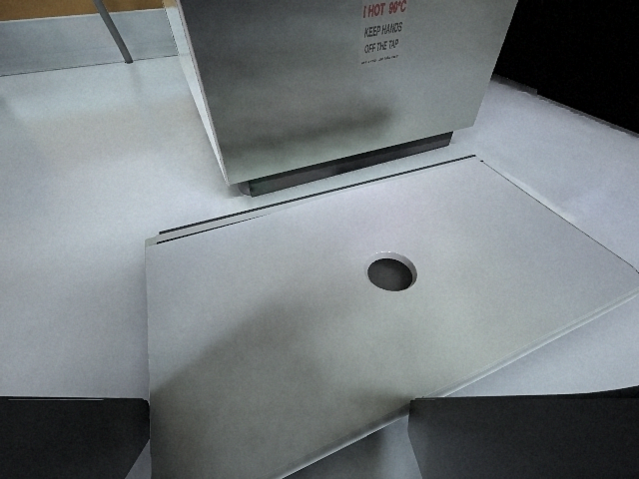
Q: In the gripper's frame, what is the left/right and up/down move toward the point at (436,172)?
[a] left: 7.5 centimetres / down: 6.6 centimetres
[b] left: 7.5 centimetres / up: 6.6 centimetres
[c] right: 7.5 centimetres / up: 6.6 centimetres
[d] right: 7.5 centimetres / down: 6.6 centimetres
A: c
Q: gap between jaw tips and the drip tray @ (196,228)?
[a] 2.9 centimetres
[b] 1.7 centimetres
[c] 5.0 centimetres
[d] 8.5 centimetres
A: d
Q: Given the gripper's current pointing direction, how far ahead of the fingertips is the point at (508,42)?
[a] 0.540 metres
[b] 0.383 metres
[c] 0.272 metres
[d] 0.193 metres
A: c
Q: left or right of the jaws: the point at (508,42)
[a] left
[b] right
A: b
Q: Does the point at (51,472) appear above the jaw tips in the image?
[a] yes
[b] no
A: b
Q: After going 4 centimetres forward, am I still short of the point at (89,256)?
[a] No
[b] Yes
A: b
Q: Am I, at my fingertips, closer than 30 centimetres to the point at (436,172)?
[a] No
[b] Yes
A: b
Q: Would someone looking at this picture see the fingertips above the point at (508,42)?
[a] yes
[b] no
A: b
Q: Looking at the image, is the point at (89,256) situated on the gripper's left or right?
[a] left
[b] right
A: a
